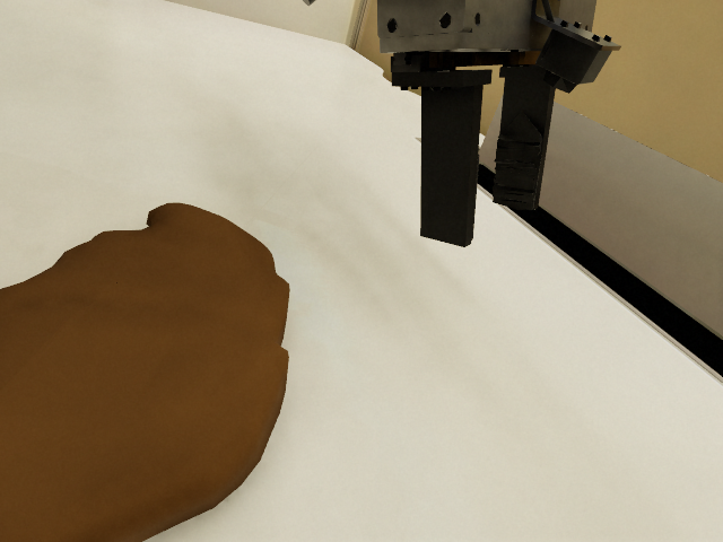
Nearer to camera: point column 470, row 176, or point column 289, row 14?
point column 470, row 176
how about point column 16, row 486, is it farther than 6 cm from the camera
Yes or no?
Yes
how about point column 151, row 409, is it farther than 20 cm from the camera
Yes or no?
No
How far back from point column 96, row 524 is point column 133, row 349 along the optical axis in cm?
3.2
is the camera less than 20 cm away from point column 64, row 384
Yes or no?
Yes
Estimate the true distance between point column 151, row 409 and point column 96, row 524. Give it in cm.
3.3
